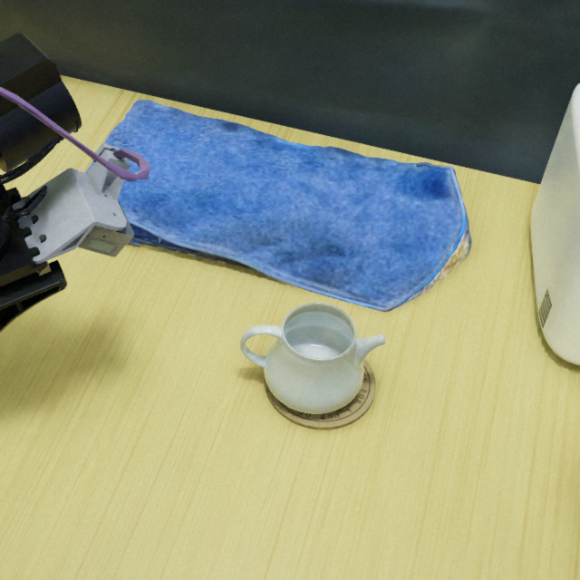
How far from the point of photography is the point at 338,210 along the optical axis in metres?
1.01

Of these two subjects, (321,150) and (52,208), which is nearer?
(52,208)

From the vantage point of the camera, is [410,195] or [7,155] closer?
[7,155]

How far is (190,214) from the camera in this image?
3.242ft

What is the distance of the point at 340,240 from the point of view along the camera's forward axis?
99.2 centimetres

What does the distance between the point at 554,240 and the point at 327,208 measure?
0.733ft

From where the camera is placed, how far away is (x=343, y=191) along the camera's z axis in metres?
1.01

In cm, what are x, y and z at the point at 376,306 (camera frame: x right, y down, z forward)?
(8.1, 1.6, 95.0)

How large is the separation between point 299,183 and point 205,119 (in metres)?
0.13

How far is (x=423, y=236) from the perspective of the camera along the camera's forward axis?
991 mm

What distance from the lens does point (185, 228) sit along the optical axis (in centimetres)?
98.0

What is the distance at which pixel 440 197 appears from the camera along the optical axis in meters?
1.00

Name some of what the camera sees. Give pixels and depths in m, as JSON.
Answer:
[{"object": "folded blue towel", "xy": [217, 184], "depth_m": 1.007}, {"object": "white teapot", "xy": [321, 341], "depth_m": 0.905}]

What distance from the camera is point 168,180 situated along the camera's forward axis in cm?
100.1

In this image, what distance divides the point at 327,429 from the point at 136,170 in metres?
0.33

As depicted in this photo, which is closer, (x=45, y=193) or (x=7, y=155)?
(x=7, y=155)

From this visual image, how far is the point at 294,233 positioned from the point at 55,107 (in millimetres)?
378

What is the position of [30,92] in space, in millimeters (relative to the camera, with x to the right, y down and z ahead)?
(-164, -125, 643)
